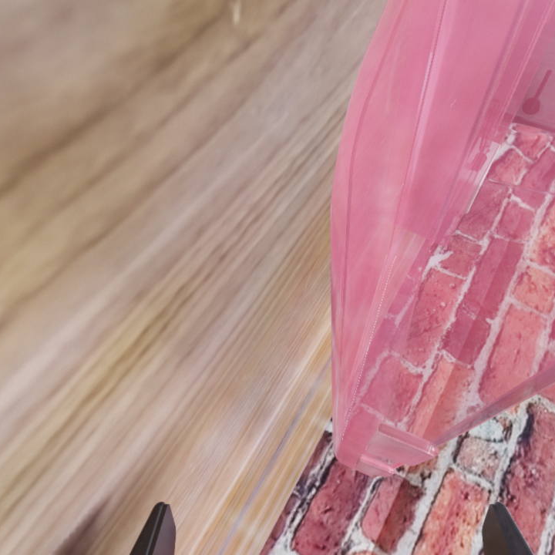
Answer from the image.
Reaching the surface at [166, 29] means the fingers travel 0.024 meters to the left, 0.100 meters up and 0.009 meters forward.
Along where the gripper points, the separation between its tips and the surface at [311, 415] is 0.207 meters.
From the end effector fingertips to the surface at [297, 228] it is 0.083 meters.
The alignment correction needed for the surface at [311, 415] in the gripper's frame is 0.006 meters to the left and 0.195 meters down.
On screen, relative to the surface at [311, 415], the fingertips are lower.
